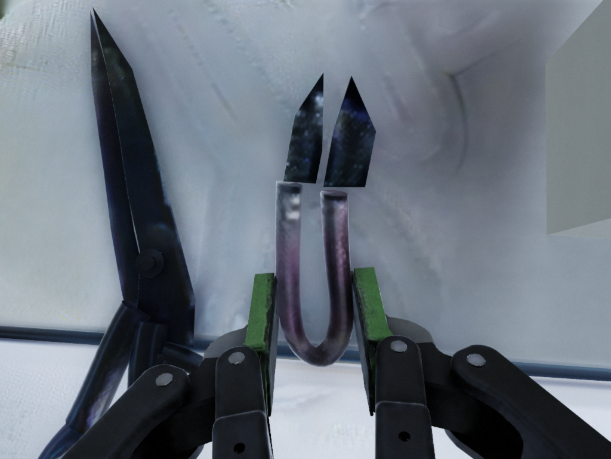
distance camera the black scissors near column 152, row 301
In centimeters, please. 17.2 centimeters
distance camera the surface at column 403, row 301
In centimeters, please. 17.7 centimeters
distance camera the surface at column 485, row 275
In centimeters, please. 17.7 centimeters
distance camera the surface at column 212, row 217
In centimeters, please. 18.5 centimeters
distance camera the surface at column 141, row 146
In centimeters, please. 18.2 centimeters
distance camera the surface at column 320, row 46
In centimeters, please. 19.4 centimeters
